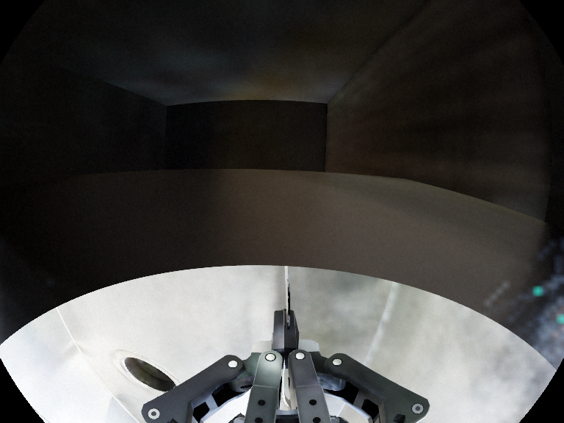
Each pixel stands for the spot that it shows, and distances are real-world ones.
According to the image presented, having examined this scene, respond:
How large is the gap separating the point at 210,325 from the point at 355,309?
0.423 feet

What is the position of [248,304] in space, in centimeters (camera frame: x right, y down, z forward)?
(-2.7, 7.5, 16.6)

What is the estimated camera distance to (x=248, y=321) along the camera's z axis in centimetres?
17.1

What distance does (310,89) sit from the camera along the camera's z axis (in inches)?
20.93

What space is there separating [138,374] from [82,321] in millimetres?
128

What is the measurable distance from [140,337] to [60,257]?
25.9 centimetres

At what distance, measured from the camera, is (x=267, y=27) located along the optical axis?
235 millimetres

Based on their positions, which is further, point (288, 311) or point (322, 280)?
point (322, 280)

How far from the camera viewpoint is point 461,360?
68 millimetres

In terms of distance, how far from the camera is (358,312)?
0.167m

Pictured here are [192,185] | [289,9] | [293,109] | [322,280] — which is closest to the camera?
[192,185]

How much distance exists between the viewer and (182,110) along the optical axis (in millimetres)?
655

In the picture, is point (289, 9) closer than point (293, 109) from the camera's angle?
Yes

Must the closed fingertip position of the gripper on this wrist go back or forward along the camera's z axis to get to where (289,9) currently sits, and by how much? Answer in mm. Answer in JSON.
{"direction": "forward", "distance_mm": 51}

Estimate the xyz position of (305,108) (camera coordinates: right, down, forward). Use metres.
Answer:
(0.079, -0.340, 0.664)

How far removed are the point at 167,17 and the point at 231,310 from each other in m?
0.353

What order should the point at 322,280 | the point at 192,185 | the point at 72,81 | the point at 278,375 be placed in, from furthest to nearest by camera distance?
the point at 72,81 > the point at 322,280 > the point at 278,375 > the point at 192,185

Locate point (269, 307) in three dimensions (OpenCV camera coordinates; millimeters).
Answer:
(-10, 78, 166)

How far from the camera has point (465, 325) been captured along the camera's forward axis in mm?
74

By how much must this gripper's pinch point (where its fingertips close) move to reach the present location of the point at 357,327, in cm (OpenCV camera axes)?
(6.6, 2.8, 3.1)

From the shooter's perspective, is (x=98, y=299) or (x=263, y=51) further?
(x=263, y=51)

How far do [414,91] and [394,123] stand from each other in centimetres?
6.1

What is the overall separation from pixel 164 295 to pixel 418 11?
403 millimetres

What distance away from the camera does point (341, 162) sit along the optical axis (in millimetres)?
514

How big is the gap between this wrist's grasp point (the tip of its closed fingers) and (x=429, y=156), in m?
0.204

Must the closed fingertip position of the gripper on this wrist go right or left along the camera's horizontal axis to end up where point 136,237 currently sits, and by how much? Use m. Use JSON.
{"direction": "left", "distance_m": 0.018}

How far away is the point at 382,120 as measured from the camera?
11.35 inches
